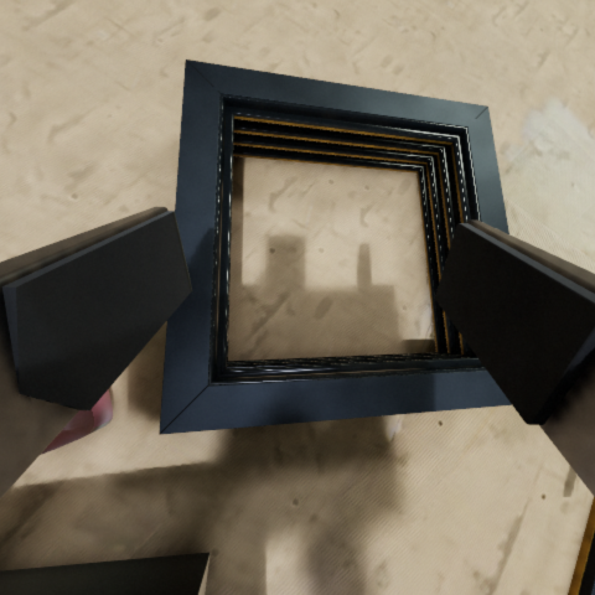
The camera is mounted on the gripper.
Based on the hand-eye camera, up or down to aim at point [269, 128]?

up

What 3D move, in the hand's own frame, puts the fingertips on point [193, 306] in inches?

2.5 inches to the left; 1.5 inches down; 1.1 inches forward

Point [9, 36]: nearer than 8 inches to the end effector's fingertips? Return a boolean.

false

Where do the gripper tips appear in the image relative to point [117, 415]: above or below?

above

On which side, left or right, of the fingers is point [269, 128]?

left

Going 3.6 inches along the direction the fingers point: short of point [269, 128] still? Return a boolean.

true

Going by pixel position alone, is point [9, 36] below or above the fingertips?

above

